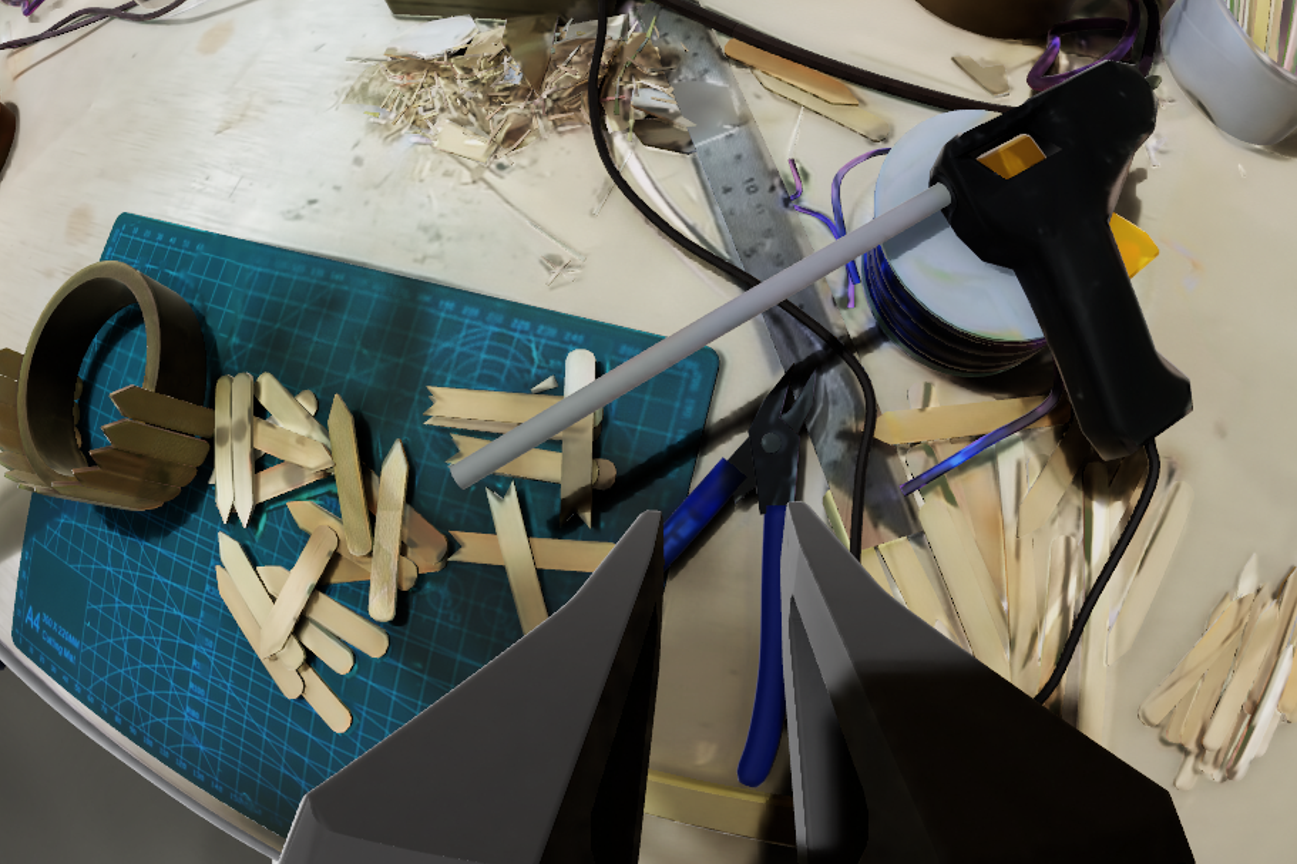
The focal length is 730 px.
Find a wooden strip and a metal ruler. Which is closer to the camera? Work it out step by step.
Wooden strip: pixel (580, 486), depth ≈ 22.7 cm
Metal ruler: pixel (709, 100), depth ≈ 26.8 cm
Comparison: 22.7 < 26.8
Closer to the camera: wooden strip
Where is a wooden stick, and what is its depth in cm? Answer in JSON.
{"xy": [360, 523], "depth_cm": 22.2}
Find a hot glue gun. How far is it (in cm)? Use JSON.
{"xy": [1067, 168], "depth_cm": 18.9}
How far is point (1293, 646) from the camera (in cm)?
20.7
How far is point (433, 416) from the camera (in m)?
0.239
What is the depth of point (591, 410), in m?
0.184
